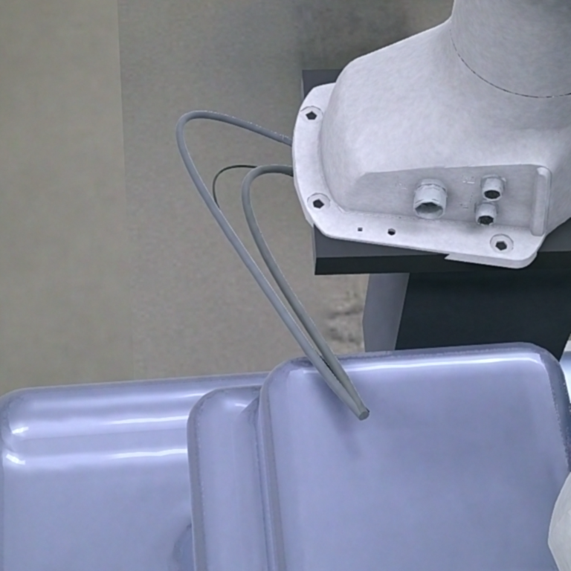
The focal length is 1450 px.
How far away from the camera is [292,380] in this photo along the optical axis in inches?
37.72

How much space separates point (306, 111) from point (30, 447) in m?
0.45

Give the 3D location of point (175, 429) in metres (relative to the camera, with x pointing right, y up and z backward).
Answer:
(-0.102, -0.133, -1.346)

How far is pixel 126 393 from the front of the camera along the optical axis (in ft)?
4.45

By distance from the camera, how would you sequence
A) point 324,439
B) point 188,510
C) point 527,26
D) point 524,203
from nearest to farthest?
point 527,26 < point 324,439 < point 524,203 < point 188,510

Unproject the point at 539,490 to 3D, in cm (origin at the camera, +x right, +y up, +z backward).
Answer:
(16.1, -13.0, -92.1)

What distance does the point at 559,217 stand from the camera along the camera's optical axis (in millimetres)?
1031

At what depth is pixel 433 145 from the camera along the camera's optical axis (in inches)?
38.32

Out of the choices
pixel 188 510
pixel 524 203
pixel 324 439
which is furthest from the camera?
pixel 188 510

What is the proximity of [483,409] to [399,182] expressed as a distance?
0.550ft

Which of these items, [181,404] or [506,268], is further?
[181,404]

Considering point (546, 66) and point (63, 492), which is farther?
point (63, 492)

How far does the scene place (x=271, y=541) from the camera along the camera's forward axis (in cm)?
94.4

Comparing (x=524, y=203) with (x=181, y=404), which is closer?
(x=524, y=203)

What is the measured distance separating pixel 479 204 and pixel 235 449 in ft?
0.79

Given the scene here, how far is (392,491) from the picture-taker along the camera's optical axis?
0.92 m

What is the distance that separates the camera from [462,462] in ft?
3.05

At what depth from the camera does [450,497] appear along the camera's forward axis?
36.08 inches

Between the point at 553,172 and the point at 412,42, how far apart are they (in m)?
0.14

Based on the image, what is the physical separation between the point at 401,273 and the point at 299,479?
246 millimetres

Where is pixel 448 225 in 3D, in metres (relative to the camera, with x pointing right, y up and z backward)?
(0.116, 0.042, -1.031)

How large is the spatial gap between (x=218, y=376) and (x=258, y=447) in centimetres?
38.4

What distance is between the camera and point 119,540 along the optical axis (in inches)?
51.23
